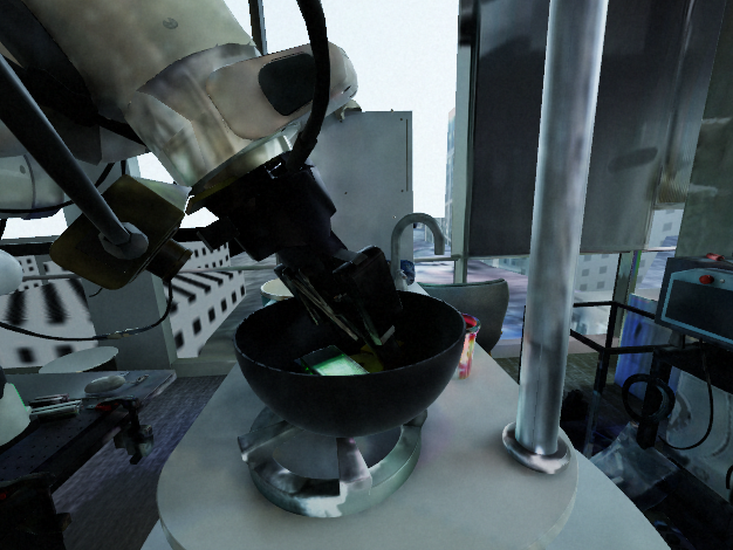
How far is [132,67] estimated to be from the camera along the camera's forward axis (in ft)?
0.446

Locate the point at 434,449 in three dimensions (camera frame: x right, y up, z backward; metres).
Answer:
(0.050, -0.127, -0.213)

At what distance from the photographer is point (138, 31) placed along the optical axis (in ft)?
0.436

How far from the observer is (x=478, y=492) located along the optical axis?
181 mm

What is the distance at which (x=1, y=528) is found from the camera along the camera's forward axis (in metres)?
0.468

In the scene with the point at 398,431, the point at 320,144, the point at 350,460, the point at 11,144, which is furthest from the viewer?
the point at 320,144

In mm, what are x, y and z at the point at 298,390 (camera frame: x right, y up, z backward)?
(-36, -60, -152)

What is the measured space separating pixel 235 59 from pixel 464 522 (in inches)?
10.92

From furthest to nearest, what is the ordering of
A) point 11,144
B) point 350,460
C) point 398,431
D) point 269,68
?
point 11,144
point 398,431
point 350,460
point 269,68

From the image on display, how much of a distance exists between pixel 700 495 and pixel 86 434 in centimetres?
203.0

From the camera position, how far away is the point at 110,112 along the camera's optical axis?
175mm

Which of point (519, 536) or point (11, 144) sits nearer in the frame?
point (519, 536)

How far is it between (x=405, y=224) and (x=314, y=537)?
46.1 cm

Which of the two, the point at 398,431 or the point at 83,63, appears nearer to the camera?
the point at 83,63

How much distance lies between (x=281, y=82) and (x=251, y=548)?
0.241 meters

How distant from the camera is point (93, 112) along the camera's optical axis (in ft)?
0.503

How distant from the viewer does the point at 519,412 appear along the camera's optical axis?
0.674ft

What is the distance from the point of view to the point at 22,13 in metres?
0.141

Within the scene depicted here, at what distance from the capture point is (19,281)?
2.008 feet

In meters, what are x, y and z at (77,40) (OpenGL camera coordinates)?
(-0.139, 0.113, -0.140)

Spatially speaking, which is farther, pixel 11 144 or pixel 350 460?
pixel 11 144

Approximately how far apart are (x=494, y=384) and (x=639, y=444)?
65.77 inches

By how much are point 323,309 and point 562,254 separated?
5.88 inches
